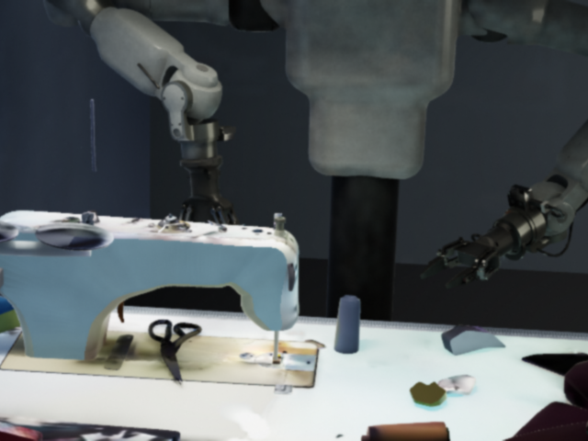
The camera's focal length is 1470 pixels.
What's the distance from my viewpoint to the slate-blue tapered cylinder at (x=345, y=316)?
252 cm
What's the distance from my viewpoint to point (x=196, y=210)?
258 cm
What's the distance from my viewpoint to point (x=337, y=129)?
269 cm
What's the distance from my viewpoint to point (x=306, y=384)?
240 cm
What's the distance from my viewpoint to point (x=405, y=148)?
269 cm
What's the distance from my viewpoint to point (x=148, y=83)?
257 cm
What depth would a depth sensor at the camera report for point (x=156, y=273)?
240 cm
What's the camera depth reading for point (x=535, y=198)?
261 cm
